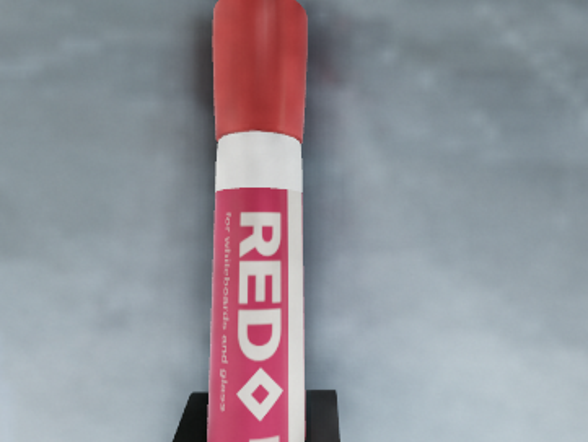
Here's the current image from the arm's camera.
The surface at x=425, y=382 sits 4 inches from the camera.
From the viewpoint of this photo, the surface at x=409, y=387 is 4 inches away.
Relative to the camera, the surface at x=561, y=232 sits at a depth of 3 inches.
